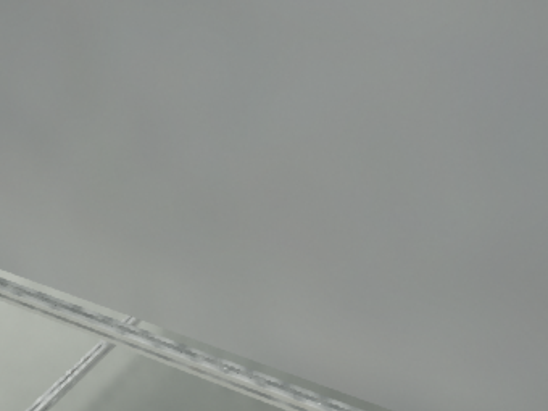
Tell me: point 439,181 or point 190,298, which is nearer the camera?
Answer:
point 439,181
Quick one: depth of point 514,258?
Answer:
0.96 meters
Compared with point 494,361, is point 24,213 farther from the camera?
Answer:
yep
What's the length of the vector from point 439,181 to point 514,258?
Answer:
0.13 meters
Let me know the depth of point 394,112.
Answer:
0.95 meters
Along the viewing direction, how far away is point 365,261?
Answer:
1.07 meters
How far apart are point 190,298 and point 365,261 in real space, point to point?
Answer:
0.33 meters
